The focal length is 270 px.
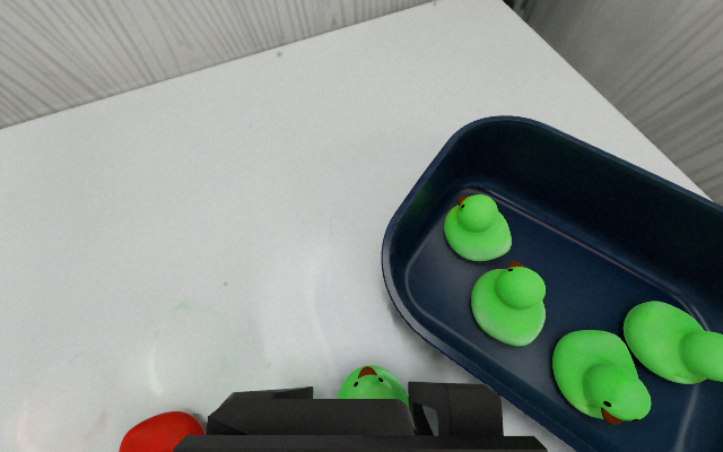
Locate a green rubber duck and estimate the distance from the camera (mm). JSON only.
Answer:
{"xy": [592, 366], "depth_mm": 166}

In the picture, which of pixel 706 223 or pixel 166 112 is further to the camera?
pixel 166 112

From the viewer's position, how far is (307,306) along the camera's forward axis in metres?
0.207

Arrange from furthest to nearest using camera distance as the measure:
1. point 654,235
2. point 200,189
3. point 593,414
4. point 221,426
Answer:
point 200,189 > point 654,235 > point 593,414 > point 221,426

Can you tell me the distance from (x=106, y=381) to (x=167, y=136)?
0.699 ft

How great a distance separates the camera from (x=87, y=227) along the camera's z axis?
0.233m

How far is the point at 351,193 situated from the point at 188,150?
16.6 centimetres

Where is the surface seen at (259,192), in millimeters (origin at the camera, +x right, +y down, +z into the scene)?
(-92, -30, 245)

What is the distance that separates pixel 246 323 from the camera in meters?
0.203

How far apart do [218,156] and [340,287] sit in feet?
0.566

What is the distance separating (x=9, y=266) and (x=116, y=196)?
91 mm

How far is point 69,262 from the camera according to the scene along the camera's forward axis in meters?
0.221

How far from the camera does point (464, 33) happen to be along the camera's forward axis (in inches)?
12.89

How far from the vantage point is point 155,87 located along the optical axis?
0.970 feet

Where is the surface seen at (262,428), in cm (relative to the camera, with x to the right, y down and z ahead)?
(-3.3, 6.7, 9.0)

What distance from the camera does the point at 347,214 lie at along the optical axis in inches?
9.32

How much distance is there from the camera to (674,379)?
0.569ft

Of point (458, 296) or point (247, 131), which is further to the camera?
point (247, 131)
